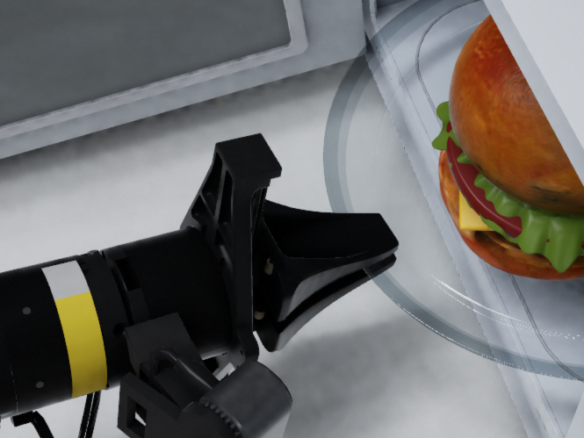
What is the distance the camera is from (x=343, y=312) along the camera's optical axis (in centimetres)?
52.4

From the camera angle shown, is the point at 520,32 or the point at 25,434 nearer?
the point at 520,32

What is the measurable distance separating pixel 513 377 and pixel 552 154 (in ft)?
0.49

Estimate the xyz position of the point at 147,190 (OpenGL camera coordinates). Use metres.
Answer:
(-0.088, 0.017, -0.580)

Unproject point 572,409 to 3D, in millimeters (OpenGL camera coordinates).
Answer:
(128, -87, -432)

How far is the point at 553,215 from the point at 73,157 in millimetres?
327

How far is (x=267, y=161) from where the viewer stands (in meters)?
0.35

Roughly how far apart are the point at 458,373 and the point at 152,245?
19.4 cm

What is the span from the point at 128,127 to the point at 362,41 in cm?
15.9

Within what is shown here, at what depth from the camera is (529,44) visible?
0.28m

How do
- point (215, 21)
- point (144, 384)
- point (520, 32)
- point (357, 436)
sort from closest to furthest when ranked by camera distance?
point (520, 32) → point (144, 384) → point (357, 436) → point (215, 21)

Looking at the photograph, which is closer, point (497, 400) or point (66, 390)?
point (66, 390)

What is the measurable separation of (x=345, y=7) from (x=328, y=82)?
0.07m

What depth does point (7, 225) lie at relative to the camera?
580mm

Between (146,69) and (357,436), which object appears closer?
(357,436)

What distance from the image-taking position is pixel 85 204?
581 mm

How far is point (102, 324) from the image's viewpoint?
0.37 metres

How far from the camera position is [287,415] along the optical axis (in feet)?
1.11

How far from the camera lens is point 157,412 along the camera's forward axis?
0.35 metres

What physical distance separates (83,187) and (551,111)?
35.9 cm

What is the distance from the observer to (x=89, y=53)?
524mm

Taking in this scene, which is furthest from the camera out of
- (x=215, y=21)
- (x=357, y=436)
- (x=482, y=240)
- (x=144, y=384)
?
(x=215, y=21)

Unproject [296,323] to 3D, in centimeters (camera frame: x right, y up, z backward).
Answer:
(0.2, -4.7, -42.3)
